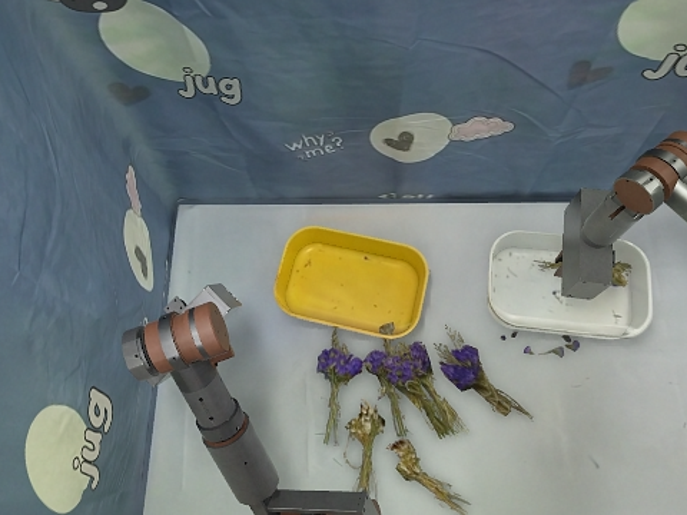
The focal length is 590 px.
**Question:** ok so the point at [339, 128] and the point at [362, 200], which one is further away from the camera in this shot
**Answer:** the point at [362, 200]

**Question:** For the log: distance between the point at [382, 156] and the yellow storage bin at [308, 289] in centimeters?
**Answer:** approximately 26.3 cm

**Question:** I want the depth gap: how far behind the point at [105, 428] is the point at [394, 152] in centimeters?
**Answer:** approximately 25.7 cm

